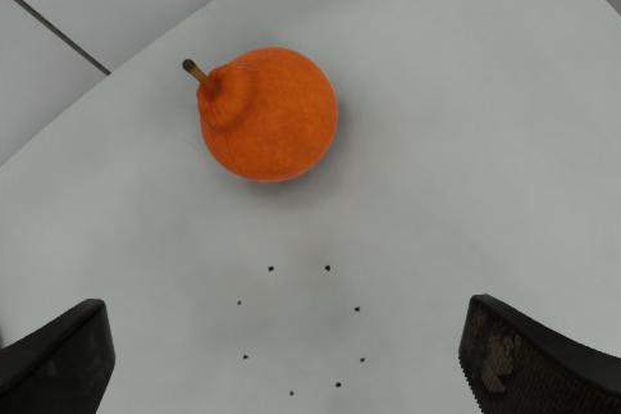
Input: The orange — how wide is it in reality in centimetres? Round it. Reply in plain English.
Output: About 8 cm across.
